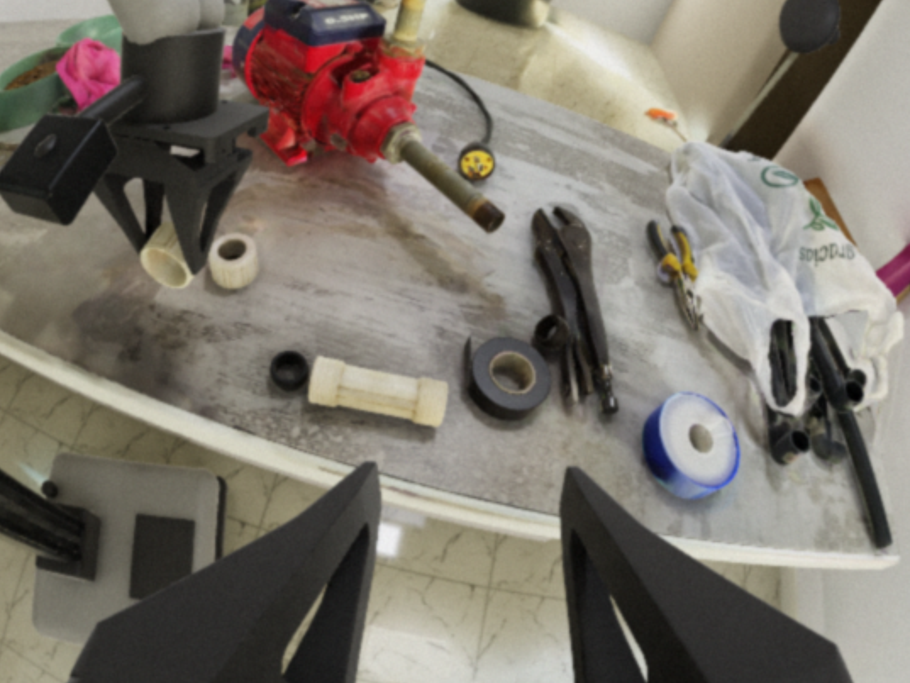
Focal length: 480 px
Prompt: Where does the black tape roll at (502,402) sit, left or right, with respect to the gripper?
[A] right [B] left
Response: [A] right

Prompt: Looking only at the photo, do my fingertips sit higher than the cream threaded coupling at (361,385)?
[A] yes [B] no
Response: [B] no

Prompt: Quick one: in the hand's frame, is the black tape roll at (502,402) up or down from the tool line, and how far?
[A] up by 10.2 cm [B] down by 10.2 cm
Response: [B] down by 10.2 cm

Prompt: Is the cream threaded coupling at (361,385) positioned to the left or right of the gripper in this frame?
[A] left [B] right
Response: [A] left

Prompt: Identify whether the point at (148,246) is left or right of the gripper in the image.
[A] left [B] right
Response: [A] left

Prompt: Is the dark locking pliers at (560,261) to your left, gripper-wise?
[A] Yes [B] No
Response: [B] No

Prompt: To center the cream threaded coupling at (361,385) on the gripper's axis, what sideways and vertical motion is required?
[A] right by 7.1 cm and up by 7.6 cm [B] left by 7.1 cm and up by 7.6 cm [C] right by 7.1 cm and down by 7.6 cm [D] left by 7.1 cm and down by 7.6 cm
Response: [D] left by 7.1 cm and down by 7.6 cm

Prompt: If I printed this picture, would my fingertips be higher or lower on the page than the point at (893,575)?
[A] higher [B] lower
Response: [A] higher

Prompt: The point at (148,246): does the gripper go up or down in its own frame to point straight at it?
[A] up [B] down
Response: [A] up

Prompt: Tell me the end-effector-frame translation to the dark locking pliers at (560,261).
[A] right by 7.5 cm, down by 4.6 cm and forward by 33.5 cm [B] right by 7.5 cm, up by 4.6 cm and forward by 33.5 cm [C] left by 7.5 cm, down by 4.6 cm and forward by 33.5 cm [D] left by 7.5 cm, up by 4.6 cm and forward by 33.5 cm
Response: [A] right by 7.5 cm, down by 4.6 cm and forward by 33.5 cm

